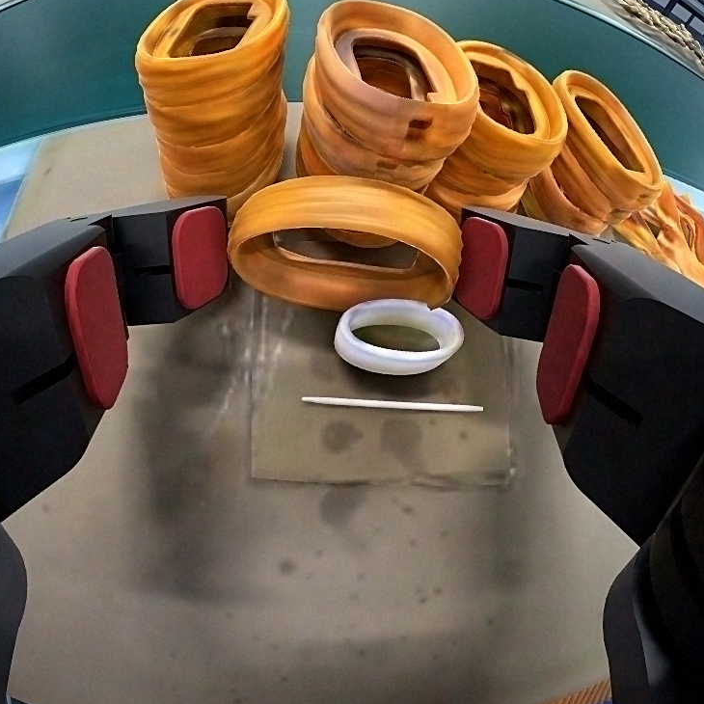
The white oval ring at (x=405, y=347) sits 18cm from the camera.
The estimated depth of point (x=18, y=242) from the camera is 7cm.
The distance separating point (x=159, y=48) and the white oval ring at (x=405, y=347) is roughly 17cm.
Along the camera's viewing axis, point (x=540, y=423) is 18cm out.
